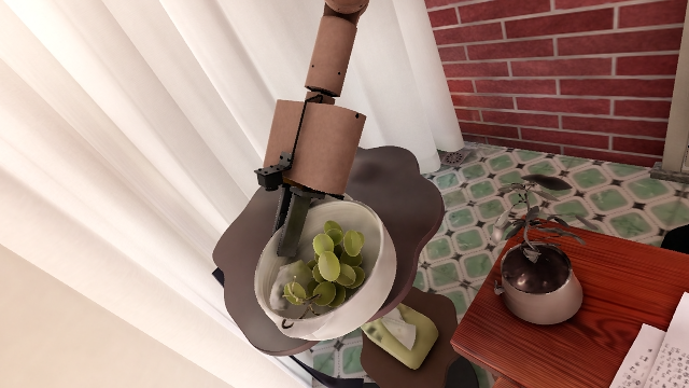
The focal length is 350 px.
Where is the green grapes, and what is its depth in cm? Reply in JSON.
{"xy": [331, 248], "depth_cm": 37.7}
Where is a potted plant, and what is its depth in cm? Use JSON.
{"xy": [534, 296], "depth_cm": 42.2}
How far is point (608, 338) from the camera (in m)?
0.406
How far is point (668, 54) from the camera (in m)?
0.856
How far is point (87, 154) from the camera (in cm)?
51.5
